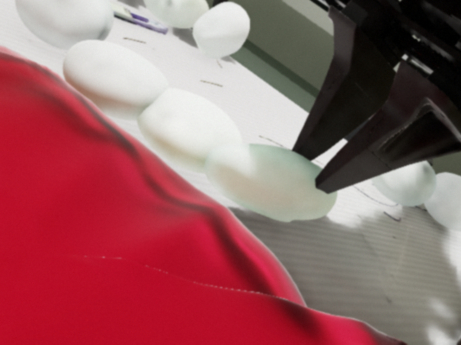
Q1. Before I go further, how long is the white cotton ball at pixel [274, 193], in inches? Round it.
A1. Around 3 inches

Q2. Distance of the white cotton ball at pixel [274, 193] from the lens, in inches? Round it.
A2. Around 9 inches

